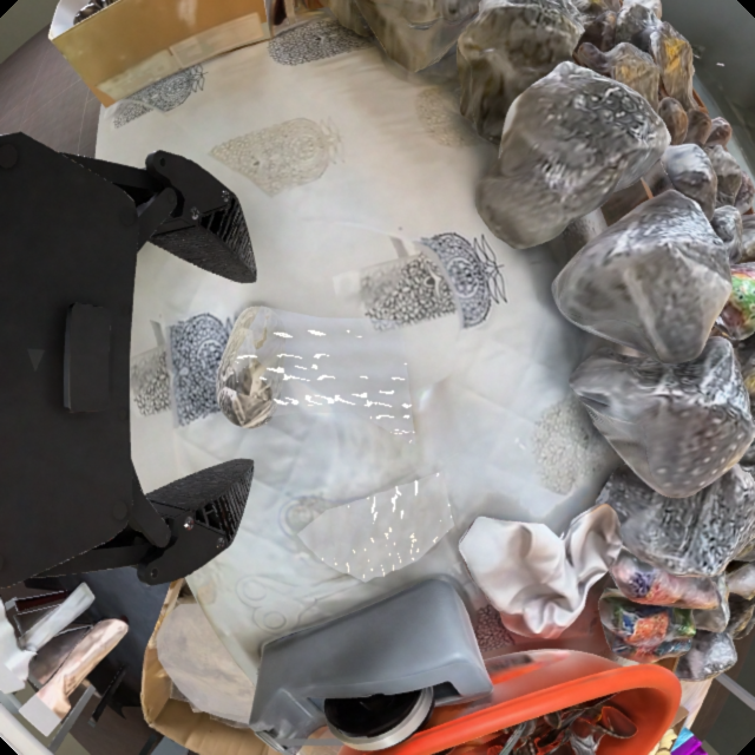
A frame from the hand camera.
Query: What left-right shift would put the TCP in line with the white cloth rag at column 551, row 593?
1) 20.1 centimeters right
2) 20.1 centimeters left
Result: 1
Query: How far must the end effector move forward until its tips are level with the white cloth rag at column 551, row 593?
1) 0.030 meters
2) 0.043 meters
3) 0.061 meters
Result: 3
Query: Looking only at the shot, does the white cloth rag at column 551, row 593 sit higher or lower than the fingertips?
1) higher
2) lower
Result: 2
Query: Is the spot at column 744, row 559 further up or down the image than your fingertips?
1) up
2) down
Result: 2
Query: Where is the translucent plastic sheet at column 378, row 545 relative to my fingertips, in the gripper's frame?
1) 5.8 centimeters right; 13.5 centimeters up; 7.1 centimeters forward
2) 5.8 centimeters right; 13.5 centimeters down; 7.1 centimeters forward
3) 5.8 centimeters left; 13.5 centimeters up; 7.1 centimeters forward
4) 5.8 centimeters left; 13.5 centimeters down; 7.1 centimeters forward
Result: 2
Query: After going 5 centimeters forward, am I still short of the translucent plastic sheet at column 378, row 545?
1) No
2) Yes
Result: 2
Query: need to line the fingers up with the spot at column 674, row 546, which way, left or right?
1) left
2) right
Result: 2
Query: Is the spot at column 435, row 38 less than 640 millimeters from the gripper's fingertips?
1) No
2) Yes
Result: 2
